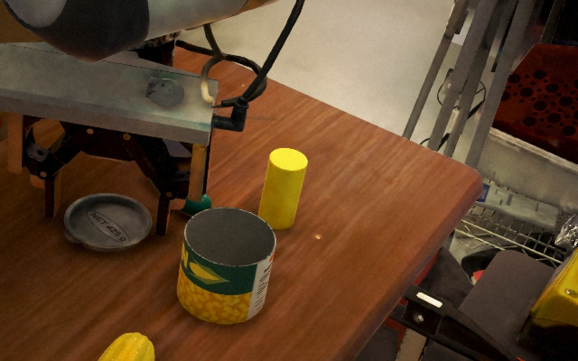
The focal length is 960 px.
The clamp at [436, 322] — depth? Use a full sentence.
The clamp at [436, 322] lies at roughly 669mm from the camera.
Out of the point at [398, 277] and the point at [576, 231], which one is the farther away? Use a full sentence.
Seen from the camera, of the point at [398, 277] and the point at [576, 231] the further one is the point at [576, 231].
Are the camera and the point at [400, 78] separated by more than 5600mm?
no
